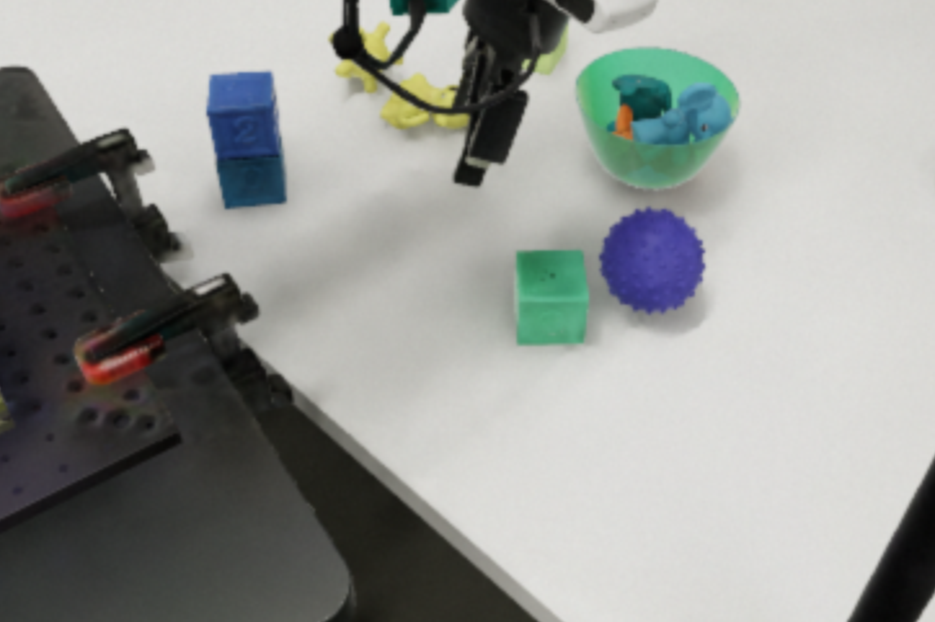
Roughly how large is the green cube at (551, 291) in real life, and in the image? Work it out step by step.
Physical span: about 7.4 cm
Edge pixels: (551, 250), (551, 345)
Apparent span = 345 - 250 = 95 px
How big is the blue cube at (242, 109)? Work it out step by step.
Physical span: about 7.3 cm
Edge pixels: (240, 72), (245, 156)
Apparent span = sqrt((245 - 240)^2 + (156 - 72)^2) = 84 px
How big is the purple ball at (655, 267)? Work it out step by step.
Physical span: about 8.2 cm
Edge pixels: (632, 214), (674, 309)
Apparent span = sqrt((674 - 632)^2 + (309 - 214)^2) = 104 px
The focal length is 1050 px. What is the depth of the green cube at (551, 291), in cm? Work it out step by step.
Distance = focal length * physical span / apparent span = 1050 * 7.4 / 95 = 81.8 cm
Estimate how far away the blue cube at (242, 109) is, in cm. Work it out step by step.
Distance = focal length * physical span / apparent span = 1050 * 7.3 / 84 = 91.2 cm
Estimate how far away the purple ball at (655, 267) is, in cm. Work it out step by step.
Distance = focal length * physical span / apparent span = 1050 * 8.2 / 104 = 82.8 cm
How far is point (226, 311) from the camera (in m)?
0.671
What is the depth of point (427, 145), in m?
1.019
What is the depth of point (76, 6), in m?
1.180
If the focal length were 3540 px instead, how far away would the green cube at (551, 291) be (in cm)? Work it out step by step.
Distance = focal length * physical span / apparent span = 3540 * 7.4 / 95 = 275.7 cm
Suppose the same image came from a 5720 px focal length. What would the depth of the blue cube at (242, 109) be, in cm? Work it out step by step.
Distance = focal length * physical span / apparent span = 5720 * 7.3 / 84 = 497.1 cm
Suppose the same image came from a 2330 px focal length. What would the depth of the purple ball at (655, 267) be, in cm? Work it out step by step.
Distance = focal length * physical span / apparent span = 2330 * 8.2 / 104 = 183.7 cm
